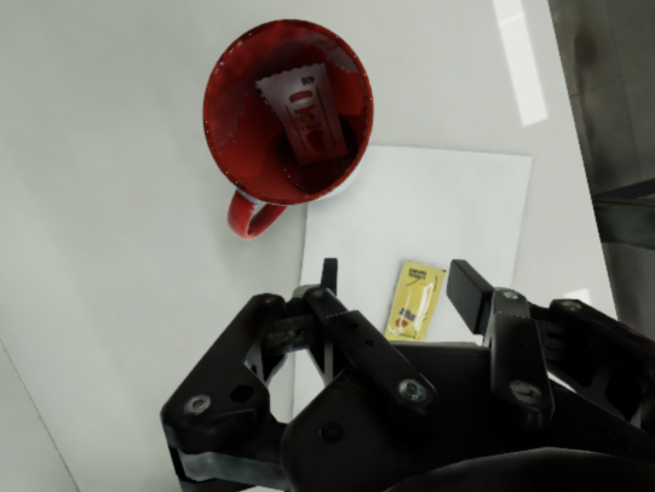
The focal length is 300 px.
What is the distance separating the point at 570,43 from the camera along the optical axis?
38.23 inches

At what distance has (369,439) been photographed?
6.3 centimetres

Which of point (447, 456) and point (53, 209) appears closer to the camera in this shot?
point (447, 456)

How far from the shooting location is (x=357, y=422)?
67 millimetres

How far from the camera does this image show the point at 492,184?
0.250 m

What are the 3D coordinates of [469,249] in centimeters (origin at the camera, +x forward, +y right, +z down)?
(26.0, 12.3, 0.4)

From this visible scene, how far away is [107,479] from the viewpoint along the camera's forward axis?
34.5cm

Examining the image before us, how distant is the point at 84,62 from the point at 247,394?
1.139 ft

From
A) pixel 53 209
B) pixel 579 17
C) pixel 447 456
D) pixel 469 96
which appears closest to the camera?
pixel 447 456

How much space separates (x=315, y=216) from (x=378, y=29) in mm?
156

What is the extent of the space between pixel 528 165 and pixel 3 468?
567 mm

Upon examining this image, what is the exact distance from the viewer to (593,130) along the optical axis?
995 millimetres

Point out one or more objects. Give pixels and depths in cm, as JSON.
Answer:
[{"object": "yellow packet", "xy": [417, 289], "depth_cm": 26.4}]

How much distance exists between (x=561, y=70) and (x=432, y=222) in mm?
147

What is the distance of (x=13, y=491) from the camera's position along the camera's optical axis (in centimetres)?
30.1

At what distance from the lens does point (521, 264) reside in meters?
0.259

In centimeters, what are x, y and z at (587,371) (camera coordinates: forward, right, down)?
(10.7, 9.4, 4.6)

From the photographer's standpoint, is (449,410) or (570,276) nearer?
(449,410)
